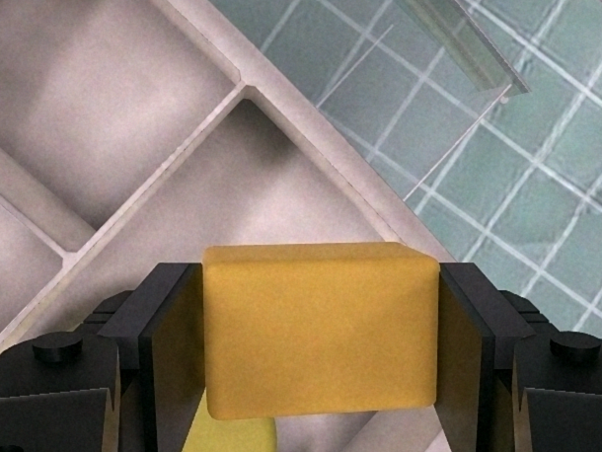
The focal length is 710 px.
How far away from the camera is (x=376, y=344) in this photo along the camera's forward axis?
0.350 feet

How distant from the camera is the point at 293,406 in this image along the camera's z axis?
0.346ft

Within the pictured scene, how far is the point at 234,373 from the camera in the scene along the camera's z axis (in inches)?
4.08

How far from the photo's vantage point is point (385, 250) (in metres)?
0.115

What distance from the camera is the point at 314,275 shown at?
0.104 m

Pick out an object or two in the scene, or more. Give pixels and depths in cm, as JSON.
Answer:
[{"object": "yellow block", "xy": [304, 295], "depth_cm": 10.4}]

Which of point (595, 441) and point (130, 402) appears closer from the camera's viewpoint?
point (595, 441)

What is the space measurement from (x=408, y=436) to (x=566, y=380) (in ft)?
0.342

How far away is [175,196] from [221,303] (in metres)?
0.080

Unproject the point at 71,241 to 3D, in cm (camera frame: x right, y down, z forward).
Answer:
(-4.8, 0.3, 15.0)

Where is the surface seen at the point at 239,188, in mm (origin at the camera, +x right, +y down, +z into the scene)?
(-16, -10, 180)

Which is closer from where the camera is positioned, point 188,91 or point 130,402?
point 130,402

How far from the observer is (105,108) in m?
0.175

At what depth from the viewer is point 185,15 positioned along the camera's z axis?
5.78 inches

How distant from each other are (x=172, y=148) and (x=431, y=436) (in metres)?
0.092

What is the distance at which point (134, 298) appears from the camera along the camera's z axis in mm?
96

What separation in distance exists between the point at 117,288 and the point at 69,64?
56 mm
